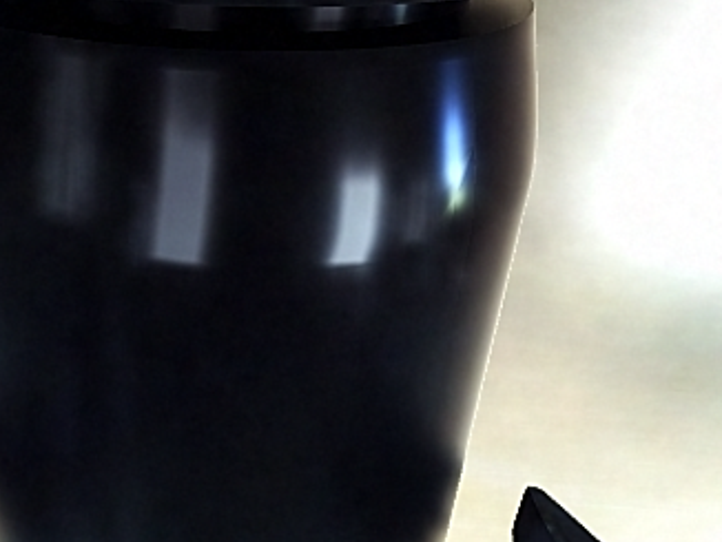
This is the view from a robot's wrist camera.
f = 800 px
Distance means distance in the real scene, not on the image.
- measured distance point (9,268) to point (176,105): 20 mm.
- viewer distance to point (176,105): 55 mm.
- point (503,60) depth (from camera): 68 mm.
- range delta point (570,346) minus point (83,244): 96 mm.
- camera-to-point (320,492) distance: 73 mm.
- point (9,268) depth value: 62 mm.
